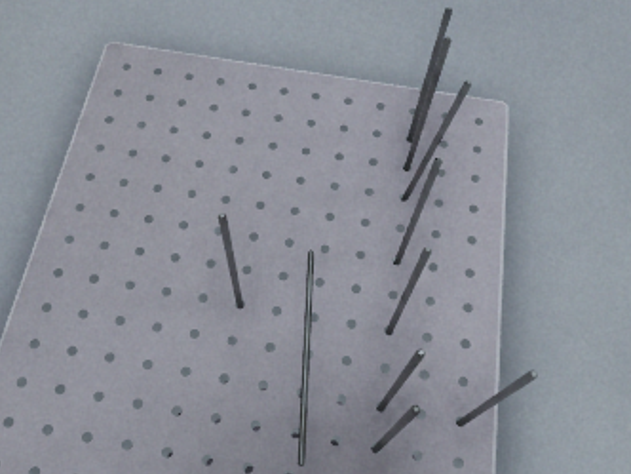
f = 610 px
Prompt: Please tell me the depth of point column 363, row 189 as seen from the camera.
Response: 6.8 inches

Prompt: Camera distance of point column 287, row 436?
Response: 5.6 inches

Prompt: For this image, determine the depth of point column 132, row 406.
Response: 5.6 inches

